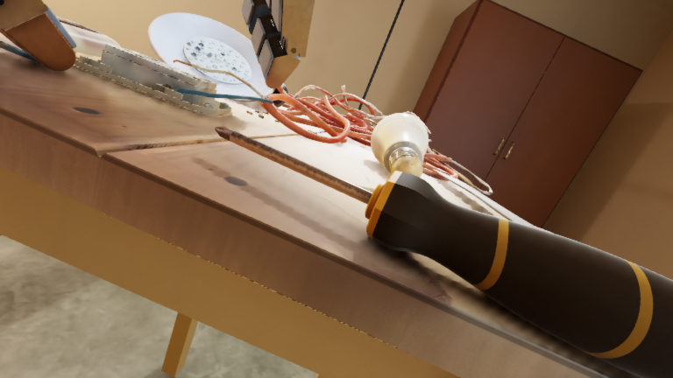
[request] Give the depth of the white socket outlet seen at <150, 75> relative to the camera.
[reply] 19.3 cm
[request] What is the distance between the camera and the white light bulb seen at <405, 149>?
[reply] 24.4 cm
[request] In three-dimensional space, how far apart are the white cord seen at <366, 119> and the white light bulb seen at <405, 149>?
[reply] 23.6 cm
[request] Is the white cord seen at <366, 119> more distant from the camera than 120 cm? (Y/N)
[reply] N
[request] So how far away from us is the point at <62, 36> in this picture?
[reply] 14.7 cm
